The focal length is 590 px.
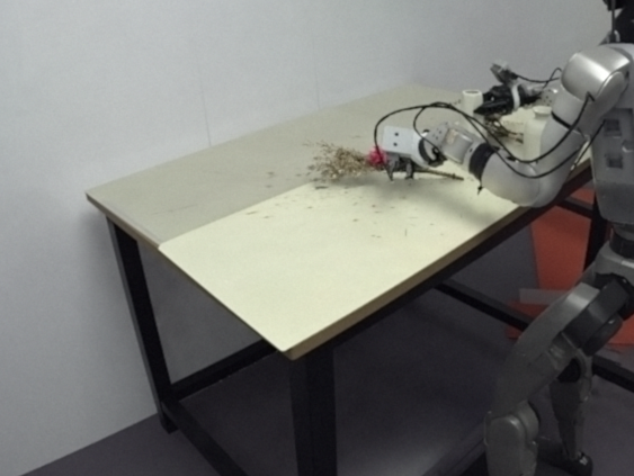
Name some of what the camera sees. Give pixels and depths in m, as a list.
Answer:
- flower bouquet (367, 164): 1.147 m

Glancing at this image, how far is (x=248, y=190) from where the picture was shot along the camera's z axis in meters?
1.185

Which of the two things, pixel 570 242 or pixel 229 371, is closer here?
pixel 229 371

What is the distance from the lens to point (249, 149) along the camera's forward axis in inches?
55.87

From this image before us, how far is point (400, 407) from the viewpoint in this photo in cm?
168.4

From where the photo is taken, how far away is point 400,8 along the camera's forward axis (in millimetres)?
1831

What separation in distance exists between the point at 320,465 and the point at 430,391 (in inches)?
35.66

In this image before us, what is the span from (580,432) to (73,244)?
135.4cm

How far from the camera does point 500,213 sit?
1.013 meters

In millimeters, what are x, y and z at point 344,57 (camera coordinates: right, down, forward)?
(91, -548, 1737)

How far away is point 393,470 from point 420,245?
0.811 metres

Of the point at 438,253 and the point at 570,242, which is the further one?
the point at 570,242

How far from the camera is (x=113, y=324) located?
1.506 meters

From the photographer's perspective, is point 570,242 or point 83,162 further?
point 570,242

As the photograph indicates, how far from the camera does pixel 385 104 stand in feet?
5.555

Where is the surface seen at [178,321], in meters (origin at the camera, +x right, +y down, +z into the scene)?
(-0.396, 0.243, 1.647)

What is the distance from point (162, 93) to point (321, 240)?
67.2 centimetres

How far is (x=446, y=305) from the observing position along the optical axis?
83.79 inches
